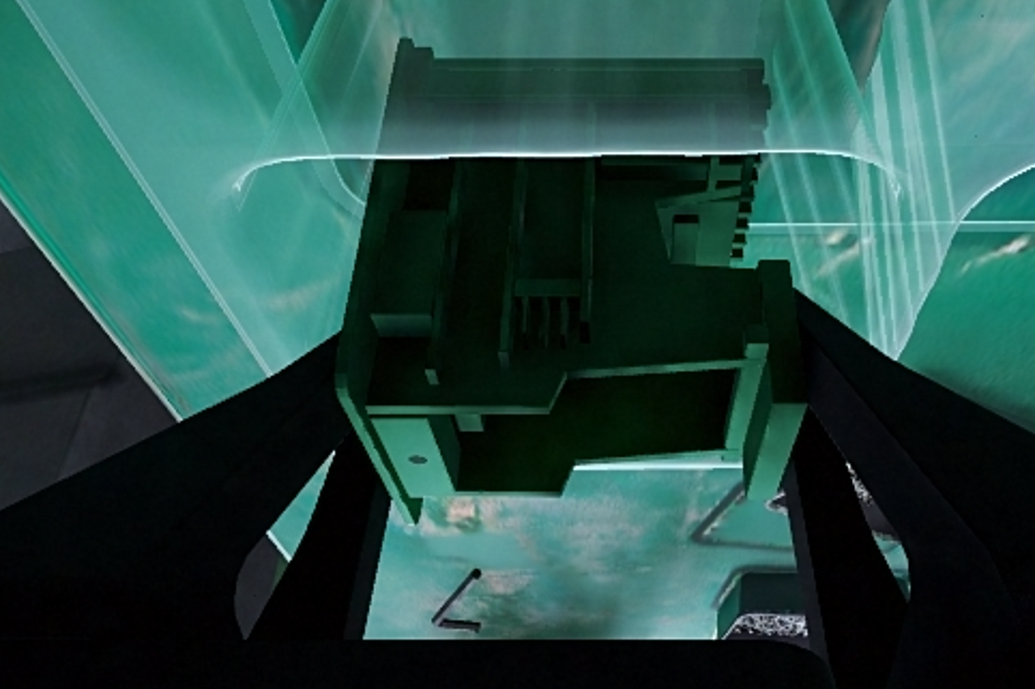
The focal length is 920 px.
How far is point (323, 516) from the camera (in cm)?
12.4
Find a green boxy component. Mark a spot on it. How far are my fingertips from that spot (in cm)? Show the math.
Where the fingertips would meet: at (587, 327), depth: about 14.3 cm
Green boxy component: at (604, 344), depth: about 12.0 cm
Ahead = object depth - fingertip depth = 12.0 - 14.3 = -2.3 cm
Right of the fingertips: about 0.3 cm
Down from the fingertips: about 0.0 cm
Straight-line distance = sqrt(ahead^2 + right^2 + down^2) = sqrt((-2.3)^2 + 0.3^2 + 0.0^2) = 2.3 cm
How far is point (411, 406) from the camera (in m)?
0.115
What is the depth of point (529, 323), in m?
0.121
